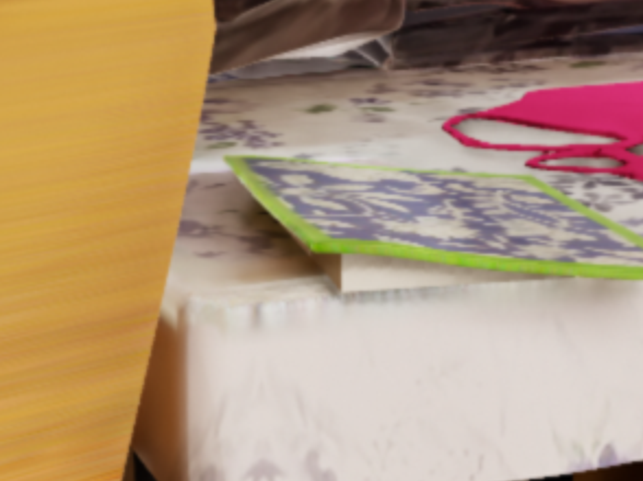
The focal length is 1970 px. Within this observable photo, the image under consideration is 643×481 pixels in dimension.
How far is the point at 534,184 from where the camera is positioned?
953mm

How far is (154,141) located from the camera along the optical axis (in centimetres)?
72.4

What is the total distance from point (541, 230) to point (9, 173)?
0.245 meters

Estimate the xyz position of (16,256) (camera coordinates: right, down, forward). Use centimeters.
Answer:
(-11.0, 0.6, 70.5)

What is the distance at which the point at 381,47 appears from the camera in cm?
139.4

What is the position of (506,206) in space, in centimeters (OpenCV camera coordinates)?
(8.2, -1.5, 88.9)

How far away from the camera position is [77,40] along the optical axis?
71.2 centimetres

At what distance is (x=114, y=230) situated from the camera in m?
0.719

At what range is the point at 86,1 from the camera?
2.339ft

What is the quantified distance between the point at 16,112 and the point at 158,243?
0.072 metres

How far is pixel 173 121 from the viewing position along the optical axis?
2.385 feet

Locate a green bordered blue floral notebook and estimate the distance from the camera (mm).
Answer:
(436, 248), 767 mm

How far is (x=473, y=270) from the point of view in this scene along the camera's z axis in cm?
77.6
